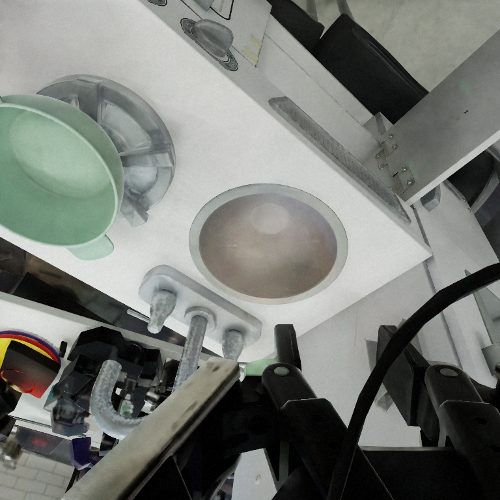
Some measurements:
> How distant is the cabinet door near (415, 137) from the gripper fingertips?
1) 22 centimeters 2) 90 centimeters 3) 45 centimeters 4) 180 centimeters
3)
> Gripper needs to face the light green pan near (53, 163). What's the shift across and up/down?
1) 20 centimeters to the right, 7 centimeters up 2) 20 centimeters to the left, 7 centimeters up 3) 20 centimeters to the left, 7 centimeters down 4) 20 centimeters to the right, 7 centimeters down
2)
> Determine the vertical component, in the gripper camera image, of the tap knob near (230, 346)'s offset from the gripper's pointing line.
1) 14 centimeters up 2) 14 centimeters down
2)
